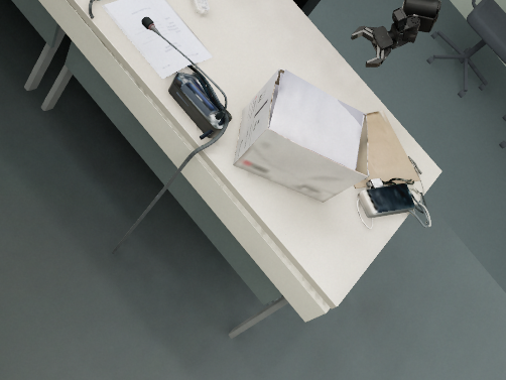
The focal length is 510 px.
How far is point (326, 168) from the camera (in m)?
1.418
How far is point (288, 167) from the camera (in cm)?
144.7
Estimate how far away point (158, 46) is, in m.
1.528
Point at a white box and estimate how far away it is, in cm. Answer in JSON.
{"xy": [299, 149], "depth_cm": 136.1}
